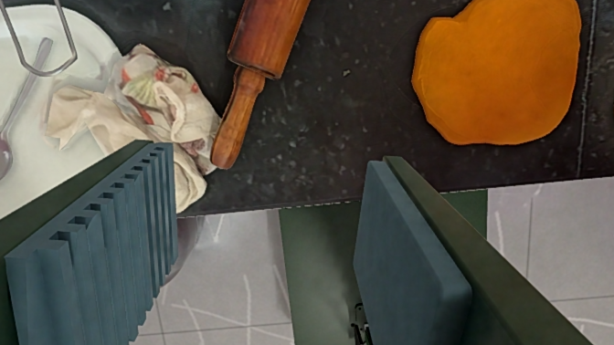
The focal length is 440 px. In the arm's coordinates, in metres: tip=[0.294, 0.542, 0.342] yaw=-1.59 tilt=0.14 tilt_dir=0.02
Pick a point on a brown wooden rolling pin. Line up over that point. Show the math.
Brown wooden rolling pin: at (263, 25)
Where the gripper would land: (286, 121)
Error right in the image ≈ -0.025 m
Error up in the image ≈ 0.081 m
Image right, in the arm's axes = (cos(yaw), sin(yaw)) = (cos(-1.59), sin(-1.59)) = (-0.019, -1.000)
Image up, in the arm's axes = (-sin(yaw), cos(yaw)) = (1.000, -0.019)
Move = error right * image right + error up * image up = -0.025 * (-0.019, -1.000) + 0.081 * (1.000, -0.019) = (0.081, 0.023) m
Target = tip + move = (0.294, 0.542) + (0.081, 0.023) = (0.375, 0.565) m
Distance to move = sqrt(0.081^2 + 0.023^2) = 0.084 m
Lined up before the move (within 0.02 m)? 0.084 >= 0.02, so no
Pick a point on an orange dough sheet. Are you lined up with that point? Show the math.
Orange dough sheet: at (460, 73)
Where the gripper would land: (286, 121)
Error right in the image ≈ 0.165 m
Error up in the image ≈ 0.057 m
Image right, in the arm's axes = (cos(yaw), sin(yaw)) = (cos(-1.59), sin(-1.59)) = (-0.019, -1.000)
Image up, in the arm's axes = (-sin(yaw), cos(yaw)) = (1.000, -0.019)
Move = error right * image right + error up * image up = 0.165 * (-0.019, -1.000) + 0.057 * (1.000, -0.019) = (0.054, -0.166) m
Target = tip + move = (0.294, 0.542) + (0.054, -0.166) = (0.348, 0.376) m
Distance to move = sqrt(0.054^2 + (-0.166)^2) = 0.175 m
Lined up (within 0.02 m)? 0.175 >= 0.02, so no
